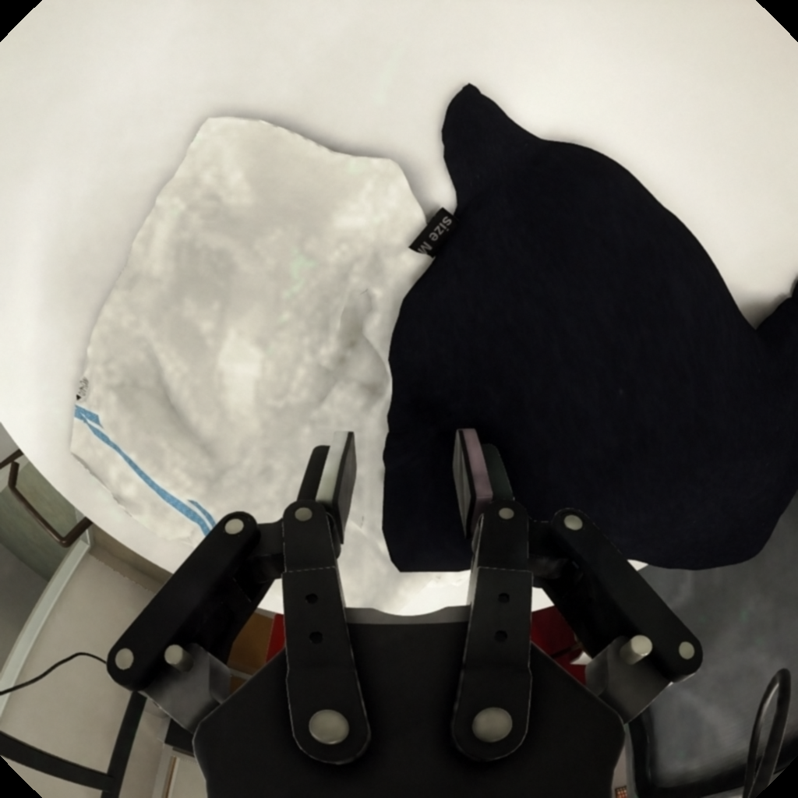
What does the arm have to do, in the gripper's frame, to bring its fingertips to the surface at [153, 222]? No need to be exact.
13 centimeters to the left, then 9 centimeters up, then 6 centimeters forward.
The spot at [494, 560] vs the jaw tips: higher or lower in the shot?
Lower.
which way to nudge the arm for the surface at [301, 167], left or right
Left.
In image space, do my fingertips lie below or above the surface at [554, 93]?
Below.
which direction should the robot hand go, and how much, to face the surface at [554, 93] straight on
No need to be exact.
7 centimeters to the right, then 14 centimeters up.
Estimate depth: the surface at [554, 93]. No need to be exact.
12 centimeters.
